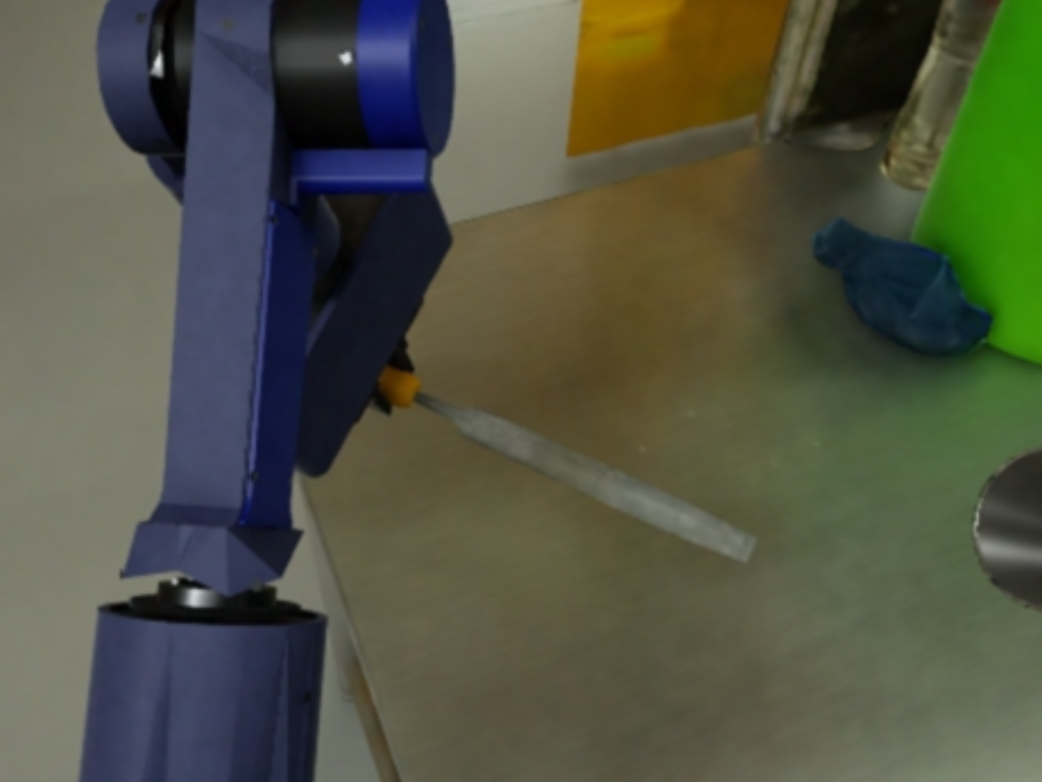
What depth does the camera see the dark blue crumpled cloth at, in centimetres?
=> About 84.4 centimetres.
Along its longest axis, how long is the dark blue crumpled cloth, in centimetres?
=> Around 16.0 centimetres, longest side.
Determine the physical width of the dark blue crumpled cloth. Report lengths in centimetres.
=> About 8.6 centimetres across.
